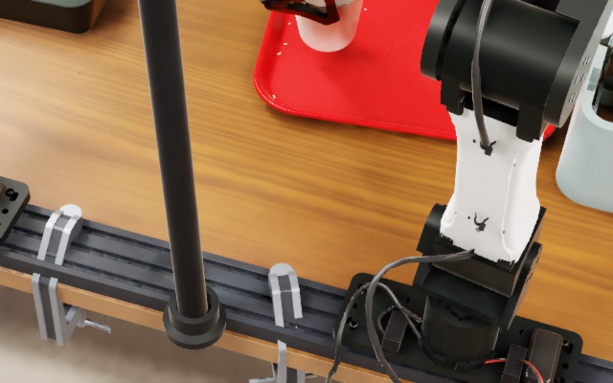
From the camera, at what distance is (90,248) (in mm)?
1198

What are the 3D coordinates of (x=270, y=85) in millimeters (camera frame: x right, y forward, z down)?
(-36, 1341, -105)

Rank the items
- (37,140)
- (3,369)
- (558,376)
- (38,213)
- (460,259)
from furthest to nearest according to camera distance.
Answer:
(3,369), (37,140), (38,213), (558,376), (460,259)

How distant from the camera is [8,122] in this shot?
1309 mm

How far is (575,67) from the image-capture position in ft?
2.552

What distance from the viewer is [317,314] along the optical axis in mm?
1162

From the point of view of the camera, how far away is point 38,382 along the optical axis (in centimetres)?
200.6

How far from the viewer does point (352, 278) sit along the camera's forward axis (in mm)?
1151

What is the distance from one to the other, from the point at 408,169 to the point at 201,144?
0.655 ft

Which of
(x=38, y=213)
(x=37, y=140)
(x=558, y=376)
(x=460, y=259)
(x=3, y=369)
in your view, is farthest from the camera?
(x=3, y=369)

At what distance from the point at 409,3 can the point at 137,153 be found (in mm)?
341

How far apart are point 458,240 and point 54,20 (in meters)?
0.562

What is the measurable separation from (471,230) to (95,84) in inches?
20.08

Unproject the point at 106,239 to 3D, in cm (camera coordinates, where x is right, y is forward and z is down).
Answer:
(-17.7, 119.9, 4.3)

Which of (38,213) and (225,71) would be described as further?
(225,71)

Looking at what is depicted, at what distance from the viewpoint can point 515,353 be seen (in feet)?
3.579

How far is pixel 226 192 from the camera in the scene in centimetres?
126.0

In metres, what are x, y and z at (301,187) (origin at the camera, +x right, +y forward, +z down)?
(-0.005, 1.267, -0.004)

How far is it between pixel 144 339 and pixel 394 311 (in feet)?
3.298

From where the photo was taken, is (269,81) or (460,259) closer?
(460,259)

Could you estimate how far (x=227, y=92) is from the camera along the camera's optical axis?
1.340 m

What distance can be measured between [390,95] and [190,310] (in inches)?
13.42

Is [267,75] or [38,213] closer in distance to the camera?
[38,213]
